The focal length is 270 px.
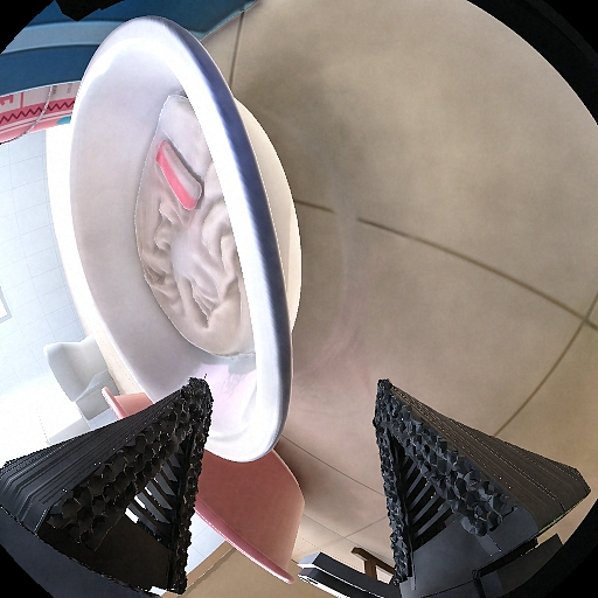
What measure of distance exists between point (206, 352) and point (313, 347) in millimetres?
136

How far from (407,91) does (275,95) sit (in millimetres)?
98

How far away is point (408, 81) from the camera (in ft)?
0.36

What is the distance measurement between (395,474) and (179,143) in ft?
0.86

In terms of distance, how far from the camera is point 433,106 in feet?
0.36

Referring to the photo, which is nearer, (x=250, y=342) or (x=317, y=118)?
(x=317, y=118)

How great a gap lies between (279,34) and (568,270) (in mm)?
253

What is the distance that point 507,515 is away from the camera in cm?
2.3

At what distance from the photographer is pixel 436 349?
0.17m

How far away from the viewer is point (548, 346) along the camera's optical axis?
11.5cm

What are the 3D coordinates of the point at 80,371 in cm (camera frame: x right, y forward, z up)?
(-149.1, 133.4, -49.7)

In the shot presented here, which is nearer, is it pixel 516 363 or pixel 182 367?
pixel 516 363

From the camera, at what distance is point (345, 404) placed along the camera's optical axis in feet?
0.79

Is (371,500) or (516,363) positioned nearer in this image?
(516,363)

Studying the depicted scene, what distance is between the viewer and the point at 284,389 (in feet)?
0.30

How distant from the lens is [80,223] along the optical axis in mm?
255

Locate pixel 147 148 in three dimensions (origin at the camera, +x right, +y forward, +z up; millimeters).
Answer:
(-170, 232, 169)
